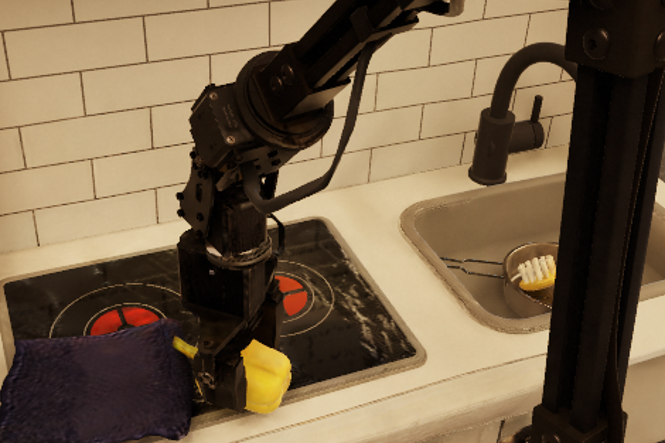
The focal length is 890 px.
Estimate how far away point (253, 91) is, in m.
0.41
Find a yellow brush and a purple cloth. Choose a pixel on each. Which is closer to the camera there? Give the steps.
Yellow brush: pixel (546, 273), depth ≈ 78.8 cm
Purple cloth: pixel (54, 392), depth ≈ 56.7 cm
Depths: 56.7 < 78.8
Closer: purple cloth
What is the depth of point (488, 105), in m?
0.83
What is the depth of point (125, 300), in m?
0.67
